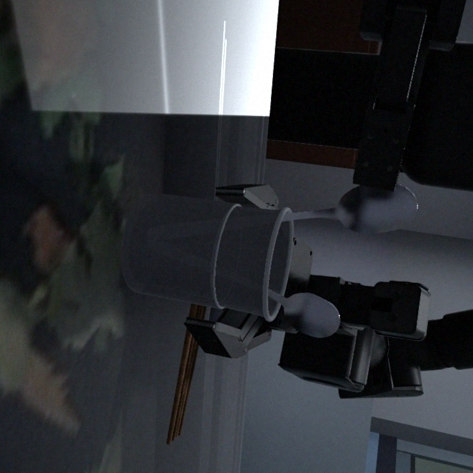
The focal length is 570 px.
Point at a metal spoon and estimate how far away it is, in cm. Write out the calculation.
Pixel: (362, 211)
Opposite edges: (294, 212), (417, 208)
Size in the image = √((417 − 294)² + (212 − 208)²) = 123 px
True size ≈ 8.4 cm
Distance from the camera = focal length × true size / size in the image = 570 × 8.4 / 123 = 38.9 cm
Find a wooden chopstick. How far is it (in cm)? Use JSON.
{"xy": [183, 359], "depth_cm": 56.2}
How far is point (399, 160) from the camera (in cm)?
33.9
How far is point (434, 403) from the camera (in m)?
1.596
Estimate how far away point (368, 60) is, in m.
0.878
